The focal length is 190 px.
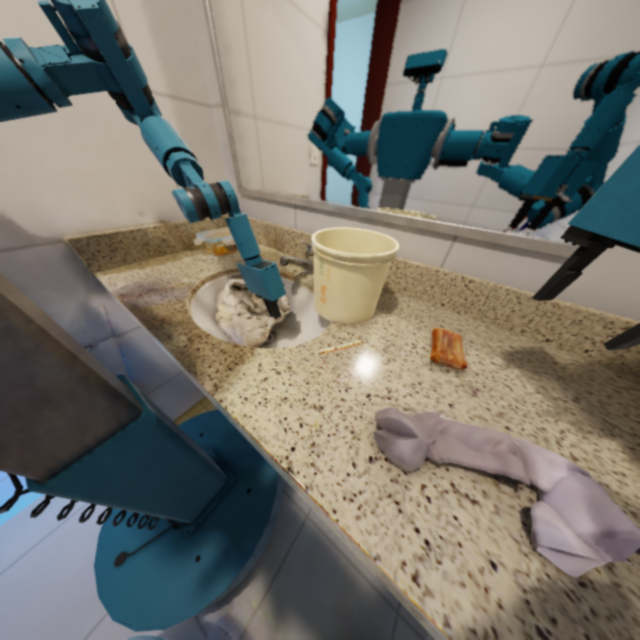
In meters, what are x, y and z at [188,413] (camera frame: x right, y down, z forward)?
(-0.798, 0.568, 1.150)

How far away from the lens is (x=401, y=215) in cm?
51.0

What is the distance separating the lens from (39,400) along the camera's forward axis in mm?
232

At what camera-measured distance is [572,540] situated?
0.177m

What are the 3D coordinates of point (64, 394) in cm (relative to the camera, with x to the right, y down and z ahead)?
(-33.4, 9.7, 24.8)

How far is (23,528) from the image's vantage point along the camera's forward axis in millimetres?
775

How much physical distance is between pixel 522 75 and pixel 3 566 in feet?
6.710

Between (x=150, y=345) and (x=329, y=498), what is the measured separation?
996mm

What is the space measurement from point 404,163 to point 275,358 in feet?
1.799

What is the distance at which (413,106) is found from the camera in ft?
1.323

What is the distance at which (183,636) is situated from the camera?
0.619m

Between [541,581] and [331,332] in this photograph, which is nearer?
[541,581]

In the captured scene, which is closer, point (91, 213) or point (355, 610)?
point (91, 213)

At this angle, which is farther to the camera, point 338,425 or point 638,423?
point 638,423

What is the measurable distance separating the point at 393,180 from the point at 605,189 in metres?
0.392

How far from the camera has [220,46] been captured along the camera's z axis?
22.35 inches

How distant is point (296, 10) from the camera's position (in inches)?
17.08
